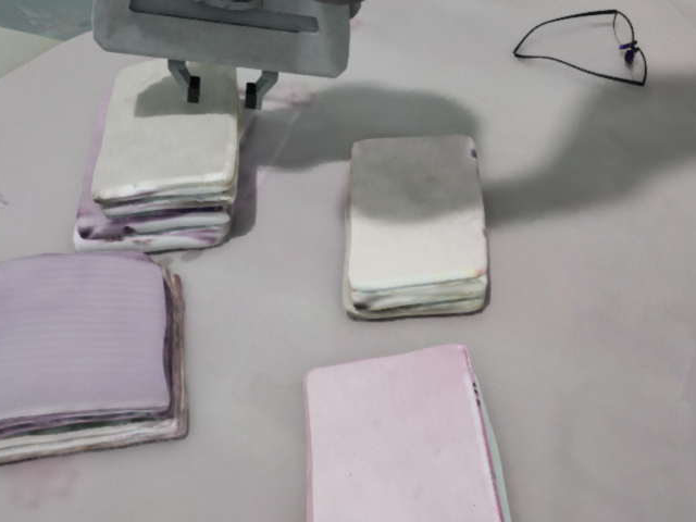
The 3D distance between the folded lilac cloth at pixel column 52, row 342 and pixel column 669, row 340 comes to 45.6 centimetres.
Subtracting the depth of the folded lilac cloth at pixel column 52, row 342 from that of pixel column 681, row 132 gives 20.3 centimetres.
The distance from the camera to pixel column 315, row 498 is 42.6 centimetres.
